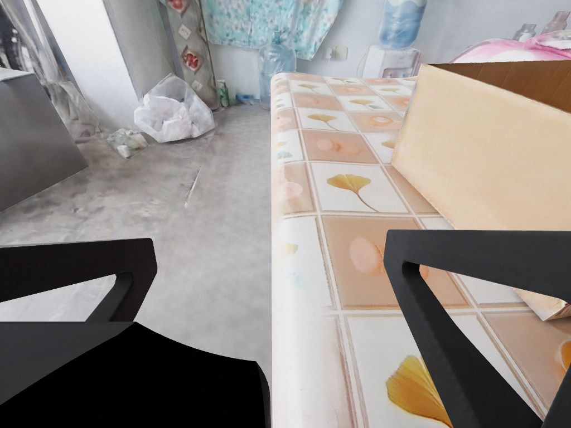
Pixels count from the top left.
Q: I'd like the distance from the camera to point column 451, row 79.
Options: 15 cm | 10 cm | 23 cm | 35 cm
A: 23 cm
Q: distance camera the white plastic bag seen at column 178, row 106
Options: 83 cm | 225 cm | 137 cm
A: 137 cm
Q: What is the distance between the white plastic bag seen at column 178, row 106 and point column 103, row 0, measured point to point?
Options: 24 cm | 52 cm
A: 52 cm
